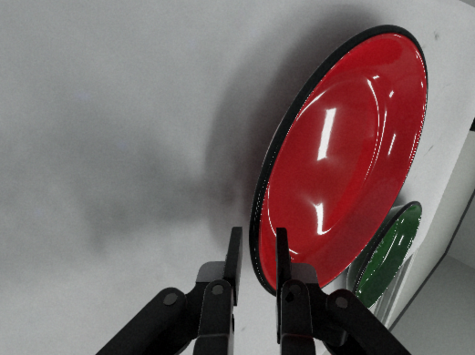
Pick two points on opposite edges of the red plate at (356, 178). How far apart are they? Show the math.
Actual size ≈ 22.0 cm
Opposite edges: (271, 293), (404, 28)
Size in the image = √((404 - 271)² + (293 - 28)²) = 297 px
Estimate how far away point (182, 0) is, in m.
0.109
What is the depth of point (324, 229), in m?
0.273
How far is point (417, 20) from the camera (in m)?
0.248
